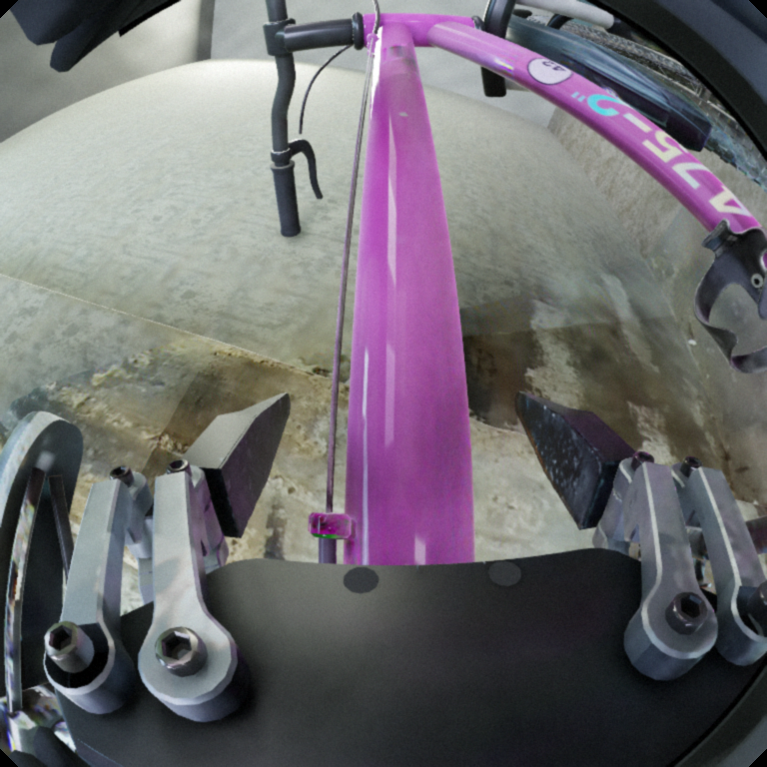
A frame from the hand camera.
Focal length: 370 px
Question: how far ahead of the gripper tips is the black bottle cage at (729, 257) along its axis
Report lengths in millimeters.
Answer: 47 mm more.

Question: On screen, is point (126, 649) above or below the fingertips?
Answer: Point (126, 649) appears below the fingertips in the photo.

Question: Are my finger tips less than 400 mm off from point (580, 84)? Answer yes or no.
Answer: yes

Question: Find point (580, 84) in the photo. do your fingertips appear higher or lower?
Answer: The fingertips are lower in the photo.

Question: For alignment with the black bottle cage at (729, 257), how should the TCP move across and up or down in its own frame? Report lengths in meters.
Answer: Shift 0.219 m right and 0.075 m up.

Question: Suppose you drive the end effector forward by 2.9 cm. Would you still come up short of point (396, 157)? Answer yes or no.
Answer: yes

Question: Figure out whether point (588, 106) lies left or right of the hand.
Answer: Right.

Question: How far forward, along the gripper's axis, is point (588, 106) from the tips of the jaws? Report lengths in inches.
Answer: Close to 5.0 in.

